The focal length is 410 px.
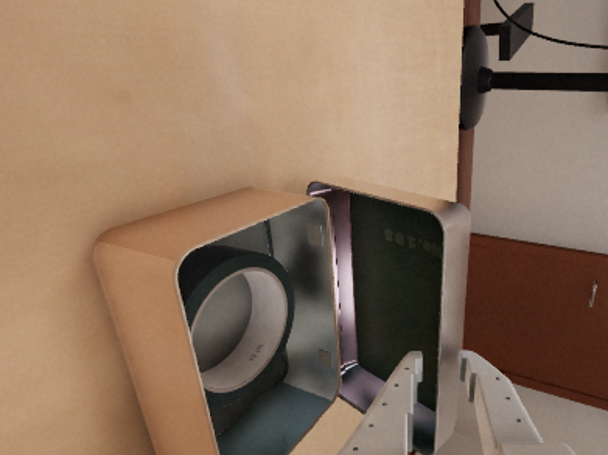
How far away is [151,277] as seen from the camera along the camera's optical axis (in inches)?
5.29

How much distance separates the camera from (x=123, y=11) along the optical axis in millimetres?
150

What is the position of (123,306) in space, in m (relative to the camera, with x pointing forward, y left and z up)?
(0.151, 0.053, -0.027)

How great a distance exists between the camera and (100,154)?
0.150 metres

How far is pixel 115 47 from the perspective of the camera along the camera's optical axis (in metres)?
0.149

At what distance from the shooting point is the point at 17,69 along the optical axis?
13.3 centimetres

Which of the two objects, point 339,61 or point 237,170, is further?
point 339,61

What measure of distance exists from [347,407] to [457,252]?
0.214 m

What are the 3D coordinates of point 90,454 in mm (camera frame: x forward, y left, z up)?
(160, 68, -79)

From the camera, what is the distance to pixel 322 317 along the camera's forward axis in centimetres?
20.4

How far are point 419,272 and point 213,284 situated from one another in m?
0.082

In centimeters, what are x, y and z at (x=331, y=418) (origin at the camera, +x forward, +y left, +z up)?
(28.9, -2.4, -13.8)

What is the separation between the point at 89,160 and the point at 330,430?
234mm

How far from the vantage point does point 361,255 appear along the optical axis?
0.201 m

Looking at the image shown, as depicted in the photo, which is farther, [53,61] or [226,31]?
[226,31]

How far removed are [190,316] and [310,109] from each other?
0.404 feet

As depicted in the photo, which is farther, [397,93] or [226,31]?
[397,93]

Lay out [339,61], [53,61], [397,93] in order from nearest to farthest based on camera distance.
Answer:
[53,61] < [339,61] < [397,93]

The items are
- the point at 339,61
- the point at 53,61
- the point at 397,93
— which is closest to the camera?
the point at 53,61

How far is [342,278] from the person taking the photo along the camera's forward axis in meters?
0.210

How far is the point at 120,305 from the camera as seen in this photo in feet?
0.497

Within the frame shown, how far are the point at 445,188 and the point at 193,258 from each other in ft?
1.024

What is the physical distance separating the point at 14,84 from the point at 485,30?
1.088 metres
